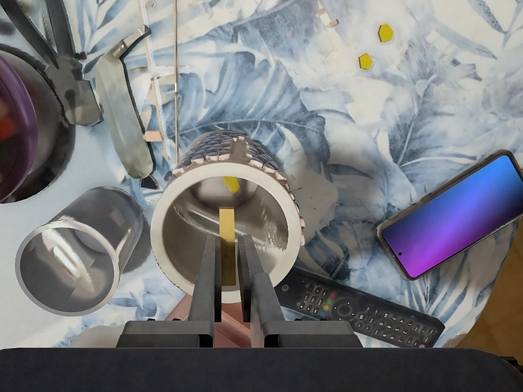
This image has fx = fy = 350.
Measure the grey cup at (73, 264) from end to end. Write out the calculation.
Real size ~ 12.0 cm
Edges: (29, 298), (141, 213)
Size in pixels = sqrt((141 - 29)**2 + (298 - 213)**2) = 141 px
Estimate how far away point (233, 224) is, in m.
0.19
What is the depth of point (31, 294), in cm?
28.1
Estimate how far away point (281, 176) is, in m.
0.21
